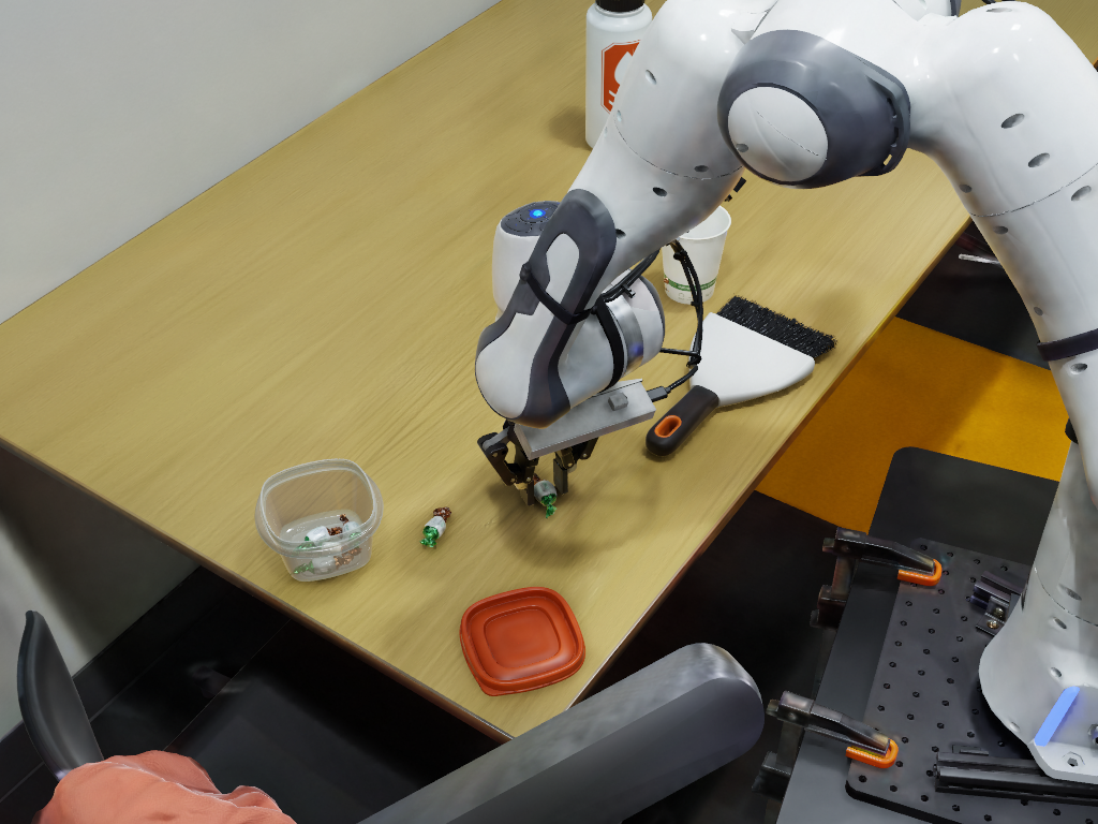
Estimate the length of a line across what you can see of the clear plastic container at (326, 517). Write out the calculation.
Real span ≈ 12.4 cm
Edge pixels: (259, 535), (382, 504)
Span in the image = sqrt((382 - 259)^2 + (535 - 504)^2) = 127 px
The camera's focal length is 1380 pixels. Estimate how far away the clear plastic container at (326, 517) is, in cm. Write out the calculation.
Distance from the camera = focal length * real span / span in the image = 1380 * 12.4 / 127 = 134.7 cm
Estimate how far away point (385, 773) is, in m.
1.543
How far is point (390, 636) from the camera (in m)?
1.341
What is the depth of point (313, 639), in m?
1.641
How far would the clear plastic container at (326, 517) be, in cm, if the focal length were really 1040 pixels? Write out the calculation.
Distance from the camera = focal length * real span / span in the image = 1040 * 12.4 / 127 = 101.5 cm
